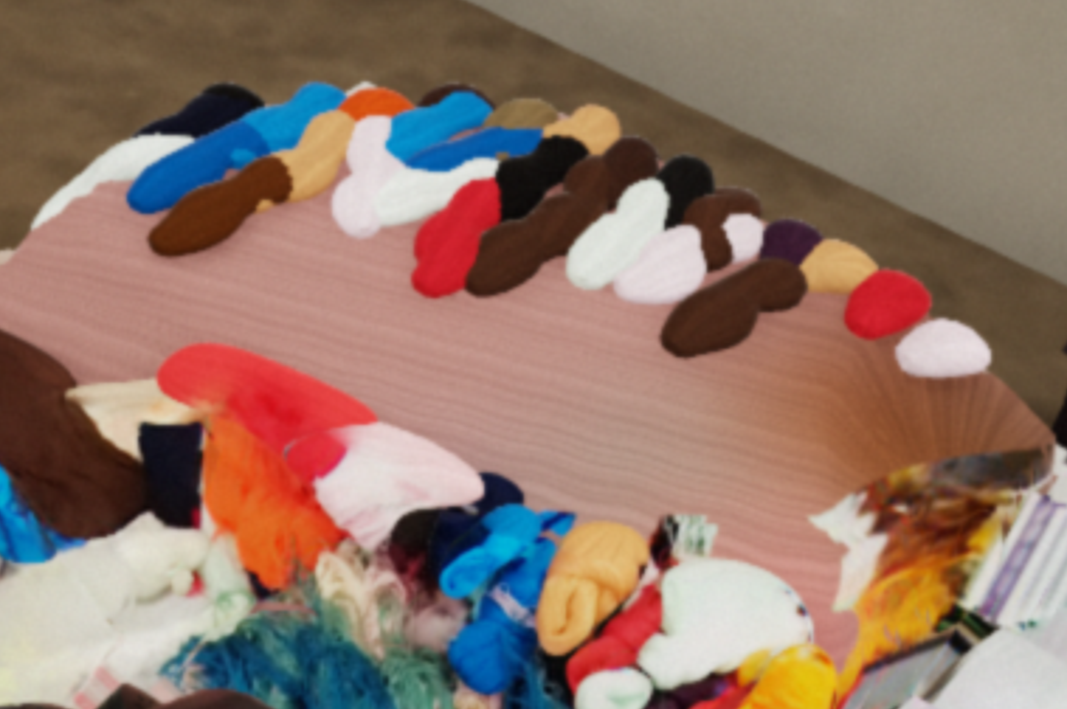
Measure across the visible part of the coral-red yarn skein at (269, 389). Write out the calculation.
Actual size ~ 8.6 cm
Opposite edges: (248, 433), (282, 365)
Size in pixels = sqrt((282 - 248)**2 + (433 - 365)**2) = 76 px
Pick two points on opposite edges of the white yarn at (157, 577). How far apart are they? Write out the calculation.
Actual size ~ 15.3 cm
Opposite edges: (104, 618), (209, 540)
Size in pixels = sqrt((209 - 104)**2 + (618 - 540)**2) = 131 px
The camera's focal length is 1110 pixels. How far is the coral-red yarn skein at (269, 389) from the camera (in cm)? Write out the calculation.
Depth = focal length * actual size / size in pixels = 1110 * 8.6 / 76 = 125.6 cm
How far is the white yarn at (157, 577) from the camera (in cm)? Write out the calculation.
Depth = focal length * actual size / size in pixels = 1110 * 15.3 / 131 = 129.6 cm
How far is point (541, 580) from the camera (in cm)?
114.1
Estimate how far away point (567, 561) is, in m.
1.110
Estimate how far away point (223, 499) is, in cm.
133.1
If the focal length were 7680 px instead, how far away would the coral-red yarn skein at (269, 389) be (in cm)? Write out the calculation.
Depth = focal length * actual size / size in pixels = 7680 * 8.6 / 76 = 869.1 cm
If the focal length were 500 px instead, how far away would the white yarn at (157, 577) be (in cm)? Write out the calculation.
Depth = focal length * actual size / size in pixels = 500 * 15.3 / 131 = 58.4 cm
